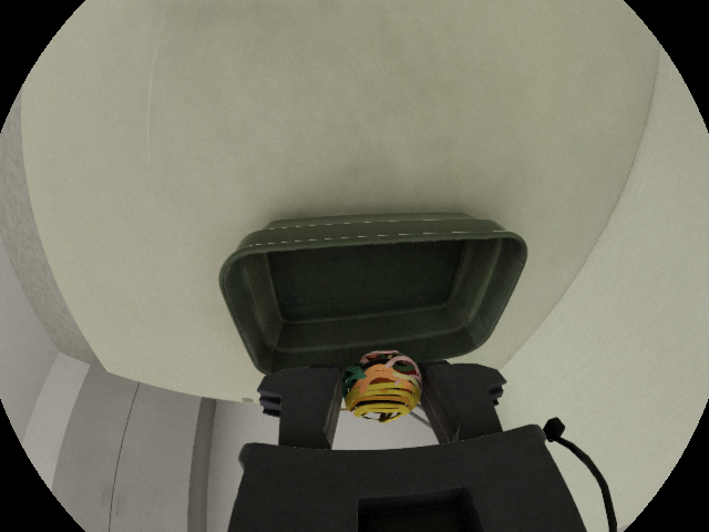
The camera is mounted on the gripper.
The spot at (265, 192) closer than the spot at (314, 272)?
yes

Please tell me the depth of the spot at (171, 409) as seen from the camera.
109.5 cm

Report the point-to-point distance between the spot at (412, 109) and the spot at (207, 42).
11.8 cm

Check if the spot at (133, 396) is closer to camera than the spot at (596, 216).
no

